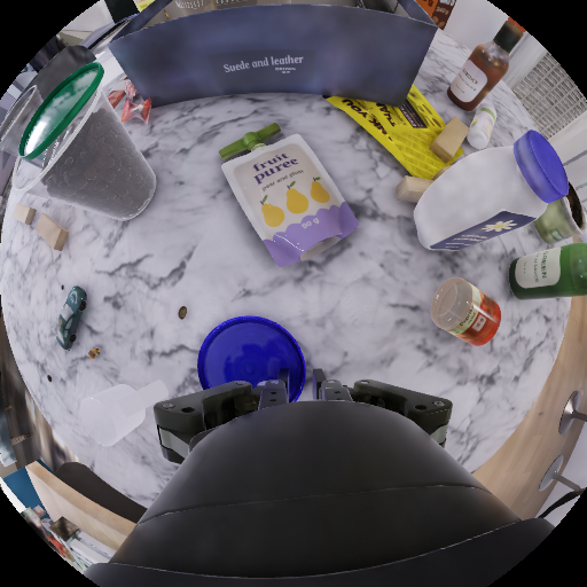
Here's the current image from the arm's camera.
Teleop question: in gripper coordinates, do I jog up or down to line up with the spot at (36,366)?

down

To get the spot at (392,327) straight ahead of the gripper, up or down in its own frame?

up

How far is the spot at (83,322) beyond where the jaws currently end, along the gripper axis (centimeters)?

1.1

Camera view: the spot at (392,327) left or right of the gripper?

right

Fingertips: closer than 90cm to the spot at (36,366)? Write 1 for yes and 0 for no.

1

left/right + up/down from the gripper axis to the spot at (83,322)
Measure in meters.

0.230 to the left / 0.036 up

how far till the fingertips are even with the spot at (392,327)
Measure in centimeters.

1.1

